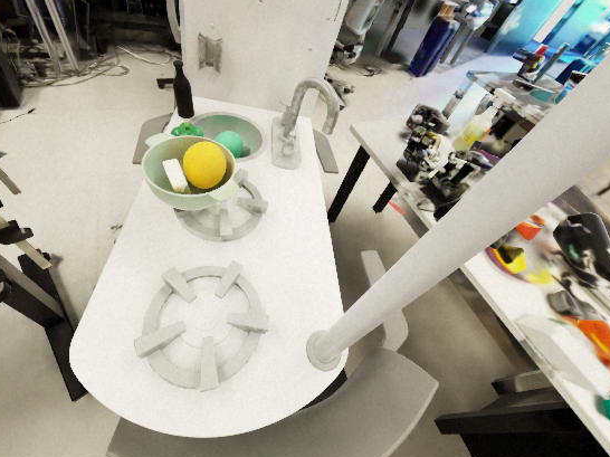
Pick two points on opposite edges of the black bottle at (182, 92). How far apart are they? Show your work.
Actual size ≈ 10.8 cm
Endpoints: (177, 60), (187, 118)
Size in the image = √((187 − 177)² + (118 − 60)²) = 59 px
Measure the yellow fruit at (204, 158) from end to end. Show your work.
Actual size ≈ 6.4 cm
Endpoints: (204, 142), (204, 188)
Size in the image = 188 − 142 = 46 px
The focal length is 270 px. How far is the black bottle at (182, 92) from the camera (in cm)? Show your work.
Depth = focal length × actual size ÷ size in the image = 270 × 10.8 ÷ 59 = 49.4 cm
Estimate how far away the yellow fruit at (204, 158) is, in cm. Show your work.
Depth = focal length × actual size ÷ size in the image = 270 × 6.4 ÷ 46 = 37.6 cm
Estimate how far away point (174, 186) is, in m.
0.355
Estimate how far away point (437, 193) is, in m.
0.970
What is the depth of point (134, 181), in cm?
150.0
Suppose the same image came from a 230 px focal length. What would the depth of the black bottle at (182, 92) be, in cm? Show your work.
Depth = focal length × actual size ÷ size in the image = 230 × 10.8 ÷ 59 = 42.1 cm
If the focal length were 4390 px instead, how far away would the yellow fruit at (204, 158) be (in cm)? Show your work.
Depth = focal length × actual size ÷ size in the image = 4390 × 6.4 ÷ 46 = 610.8 cm
